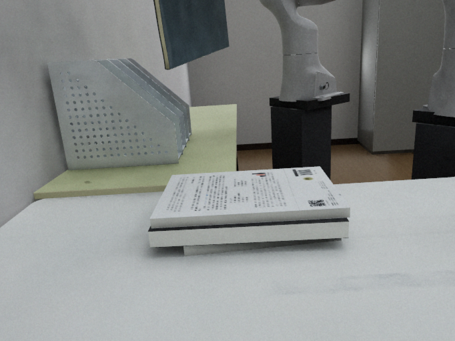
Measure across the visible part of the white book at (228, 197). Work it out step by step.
Physical span ≈ 25.6 cm
Endpoints: (158, 201), (338, 191)
Span in pixels = sqrt((338 - 158)^2 + (201 - 191)^2) = 180 px
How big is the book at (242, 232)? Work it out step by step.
Physical span ≈ 25.4 cm
Endpoints: (148, 237), (348, 228)
Span in pixels = sqrt((348 - 148)^2 + (237 - 228)^2) = 200 px
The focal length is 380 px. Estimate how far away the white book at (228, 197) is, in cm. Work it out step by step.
Depth = focal length * physical span / span in pixels = 380 * 25.6 / 180 = 54.0 cm
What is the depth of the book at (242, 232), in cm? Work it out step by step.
Depth = focal length * physical span / span in pixels = 380 * 25.4 / 200 = 48.3 cm
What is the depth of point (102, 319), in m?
0.389
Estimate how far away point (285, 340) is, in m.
0.345
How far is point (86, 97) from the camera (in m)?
0.826
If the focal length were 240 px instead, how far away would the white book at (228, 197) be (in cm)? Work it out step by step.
Depth = focal length * physical span / span in pixels = 240 * 25.6 / 180 = 34.1 cm
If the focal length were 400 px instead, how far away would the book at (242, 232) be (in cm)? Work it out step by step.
Depth = focal length * physical span / span in pixels = 400 * 25.4 / 200 = 50.8 cm
